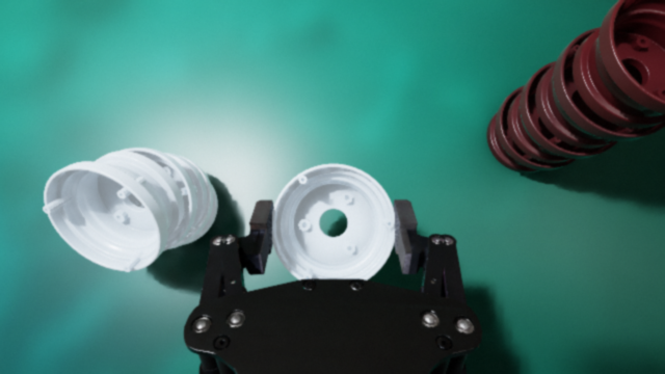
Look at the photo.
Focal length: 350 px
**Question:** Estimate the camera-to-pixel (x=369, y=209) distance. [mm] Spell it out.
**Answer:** One hundred eighty-nine millimetres

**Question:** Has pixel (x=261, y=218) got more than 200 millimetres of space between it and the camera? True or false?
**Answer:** False

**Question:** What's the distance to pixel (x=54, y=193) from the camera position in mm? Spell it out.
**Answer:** One hundred seventy millimetres

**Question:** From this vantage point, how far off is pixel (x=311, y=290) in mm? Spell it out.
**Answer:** One hundred eighteen millimetres

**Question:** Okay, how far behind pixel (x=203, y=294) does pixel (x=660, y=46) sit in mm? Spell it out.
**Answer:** Forty-eight millimetres

